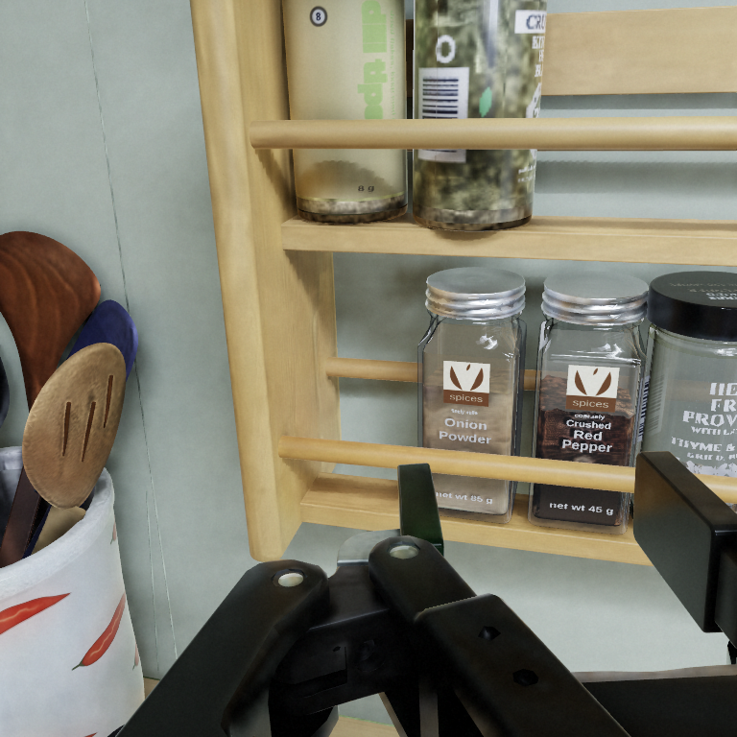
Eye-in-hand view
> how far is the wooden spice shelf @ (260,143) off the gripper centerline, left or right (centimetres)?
7.4 centimetres to the left
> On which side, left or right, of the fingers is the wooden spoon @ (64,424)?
left
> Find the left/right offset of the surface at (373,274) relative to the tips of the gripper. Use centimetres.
3.3 centimetres to the left
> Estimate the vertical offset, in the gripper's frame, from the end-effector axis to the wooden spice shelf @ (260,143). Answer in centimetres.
8.1 centimetres up
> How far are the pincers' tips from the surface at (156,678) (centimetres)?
43.0 centimetres
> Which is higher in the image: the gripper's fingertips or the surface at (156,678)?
the gripper's fingertips
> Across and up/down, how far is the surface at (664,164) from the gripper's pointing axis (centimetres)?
8.9 centimetres to the right, 7.4 centimetres up
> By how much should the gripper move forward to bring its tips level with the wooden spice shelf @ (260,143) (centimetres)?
11.7 centimetres
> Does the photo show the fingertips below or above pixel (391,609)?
above
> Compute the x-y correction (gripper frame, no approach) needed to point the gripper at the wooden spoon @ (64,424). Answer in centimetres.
17.1 centimetres to the left, 3.8 centimetres down
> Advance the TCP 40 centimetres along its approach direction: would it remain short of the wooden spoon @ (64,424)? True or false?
false
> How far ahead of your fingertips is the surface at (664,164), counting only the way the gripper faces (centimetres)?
16.8 centimetres
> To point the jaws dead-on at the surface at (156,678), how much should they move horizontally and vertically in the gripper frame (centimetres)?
18.2 centimetres to the left, 26.8 centimetres down
